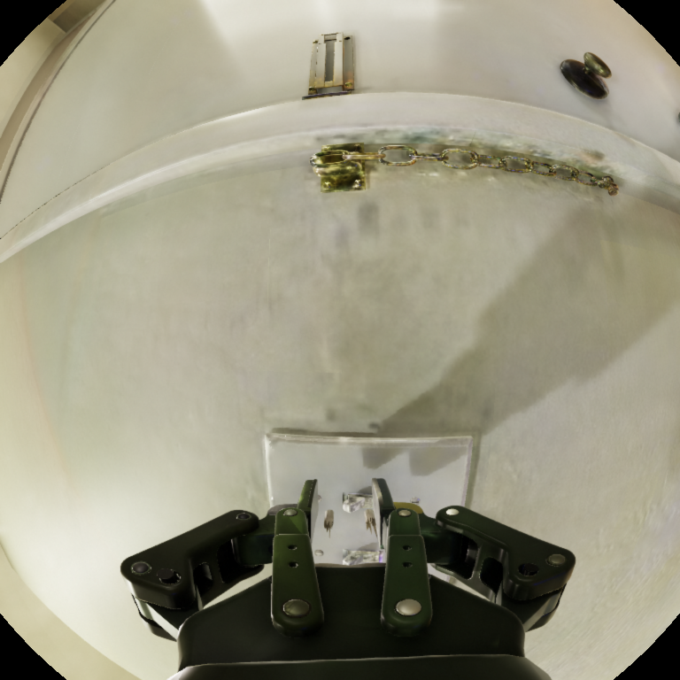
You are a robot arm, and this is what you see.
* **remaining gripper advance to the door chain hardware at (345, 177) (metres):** 0.007
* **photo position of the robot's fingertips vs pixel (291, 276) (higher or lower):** lower
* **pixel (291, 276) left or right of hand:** left
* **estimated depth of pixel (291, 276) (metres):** 0.175
